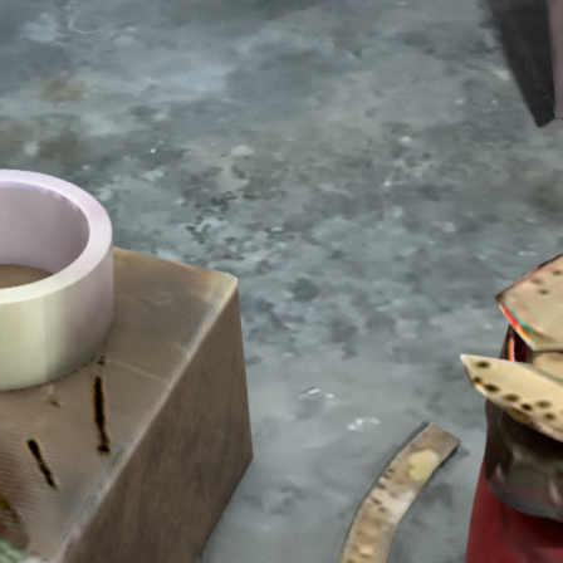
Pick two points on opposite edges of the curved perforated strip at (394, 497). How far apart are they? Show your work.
Physical size ≈ 1.9 cm
Endpoints: (374, 485), (409, 507)
Size in pixels = √((409 − 374)² + (507 − 485)²) = 41 px
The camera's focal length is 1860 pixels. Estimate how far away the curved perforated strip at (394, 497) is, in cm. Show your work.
Depth = focal length × physical size / size in pixels = 1860 × 1.9 / 41 = 86.2 cm
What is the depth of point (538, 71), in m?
1.182
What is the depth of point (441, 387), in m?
0.919
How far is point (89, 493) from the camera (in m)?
0.702
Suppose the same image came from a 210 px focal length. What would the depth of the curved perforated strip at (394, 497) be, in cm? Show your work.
Depth = focal length × physical size / size in pixels = 210 × 1.9 / 41 = 9.7 cm
